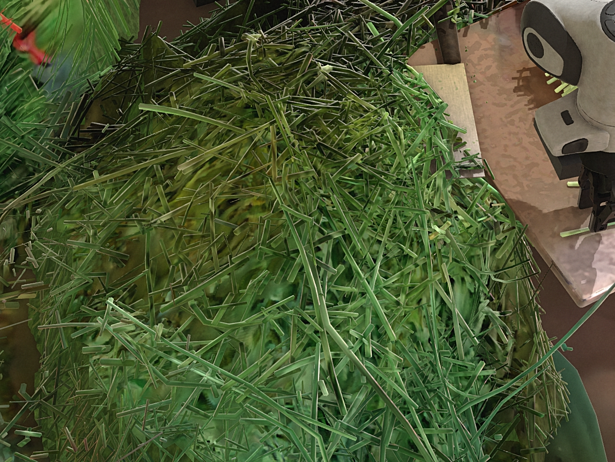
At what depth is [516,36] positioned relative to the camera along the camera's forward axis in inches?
104.40

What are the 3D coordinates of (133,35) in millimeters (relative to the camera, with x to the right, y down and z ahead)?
(-258, -289, 2947)

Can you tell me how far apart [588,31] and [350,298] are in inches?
18.57

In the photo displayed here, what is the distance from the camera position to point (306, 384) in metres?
2.457

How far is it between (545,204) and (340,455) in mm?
409

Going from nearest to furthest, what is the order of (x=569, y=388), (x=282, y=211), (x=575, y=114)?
(x=575, y=114), (x=282, y=211), (x=569, y=388)

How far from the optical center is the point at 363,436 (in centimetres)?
243.9

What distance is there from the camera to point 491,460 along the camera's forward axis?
2557 mm

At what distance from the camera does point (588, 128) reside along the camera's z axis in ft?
7.573

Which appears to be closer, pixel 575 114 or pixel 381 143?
pixel 575 114

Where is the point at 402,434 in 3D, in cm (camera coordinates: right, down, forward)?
(11.8, 25.3, 246.7)

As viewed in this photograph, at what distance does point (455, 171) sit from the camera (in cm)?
250.4

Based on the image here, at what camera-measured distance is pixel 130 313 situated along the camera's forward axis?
100.25 inches

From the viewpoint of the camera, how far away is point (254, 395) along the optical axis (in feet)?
8.009

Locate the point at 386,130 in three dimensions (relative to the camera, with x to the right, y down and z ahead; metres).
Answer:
(0.099, -0.126, 2.505)

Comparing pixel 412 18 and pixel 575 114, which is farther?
pixel 412 18

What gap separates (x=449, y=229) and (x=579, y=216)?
6.46 inches

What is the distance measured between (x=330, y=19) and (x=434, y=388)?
545 millimetres

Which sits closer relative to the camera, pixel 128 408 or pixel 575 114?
pixel 575 114

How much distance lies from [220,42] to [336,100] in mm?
227

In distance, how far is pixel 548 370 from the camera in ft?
8.483

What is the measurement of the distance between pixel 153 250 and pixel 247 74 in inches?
10.54

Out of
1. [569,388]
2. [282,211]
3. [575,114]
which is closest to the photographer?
[575,114]
